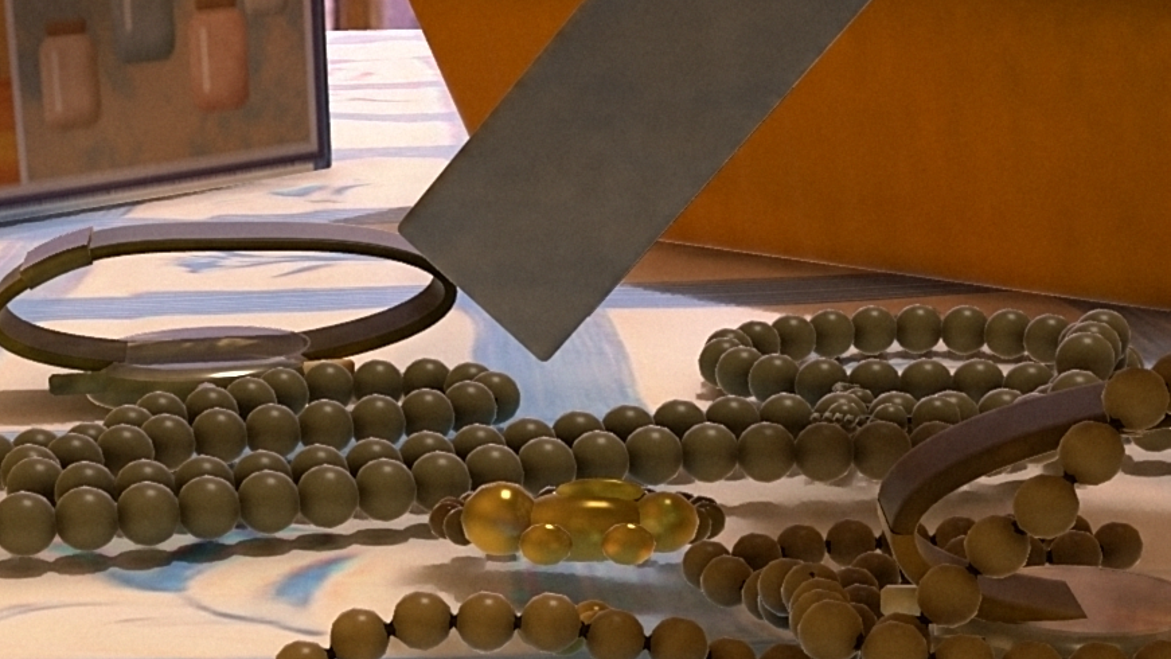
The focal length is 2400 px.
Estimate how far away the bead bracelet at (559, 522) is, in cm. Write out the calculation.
Actual span: about 3.8 cm
Edges: (428, 522), (725, 522)
Span in pixels = 725 - 428 = 297 px
Depth = focal length * actual span / span in pixels = 2400 * 3.8 / 297 = 30.7 cm
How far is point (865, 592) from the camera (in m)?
0.274
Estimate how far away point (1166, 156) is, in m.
0.436
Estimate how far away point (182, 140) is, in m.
0.644
